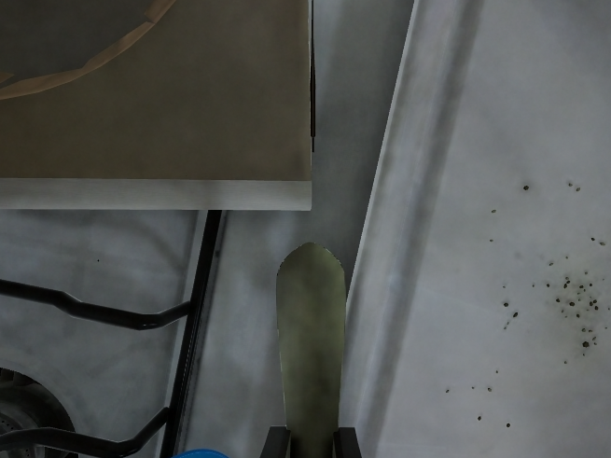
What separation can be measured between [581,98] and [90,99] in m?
0.144

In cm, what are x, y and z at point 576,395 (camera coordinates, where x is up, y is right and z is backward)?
(-6.3, 10.2, -10.6)

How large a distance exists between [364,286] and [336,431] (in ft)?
0.151

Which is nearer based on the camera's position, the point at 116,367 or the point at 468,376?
the point at 468,376

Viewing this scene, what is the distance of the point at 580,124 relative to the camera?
0.105 meters

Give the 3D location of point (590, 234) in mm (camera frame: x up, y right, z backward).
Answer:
(-2, 104, -105)

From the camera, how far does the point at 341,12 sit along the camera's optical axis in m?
0.150

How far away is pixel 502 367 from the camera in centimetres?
10.7

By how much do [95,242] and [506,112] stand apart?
0.211 meters

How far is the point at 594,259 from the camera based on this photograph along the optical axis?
0.105 m

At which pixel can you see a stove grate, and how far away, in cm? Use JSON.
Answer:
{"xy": [92, 451], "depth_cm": 12.8}

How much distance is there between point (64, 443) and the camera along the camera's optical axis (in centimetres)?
12.8

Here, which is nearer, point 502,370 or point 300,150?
point 300,150

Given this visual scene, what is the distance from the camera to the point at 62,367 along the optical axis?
7.17 inches

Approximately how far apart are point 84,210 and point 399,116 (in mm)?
178

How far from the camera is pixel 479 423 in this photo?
0.107 m

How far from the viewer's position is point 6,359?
7.09 inches

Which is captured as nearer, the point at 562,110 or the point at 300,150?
the point at 300,150
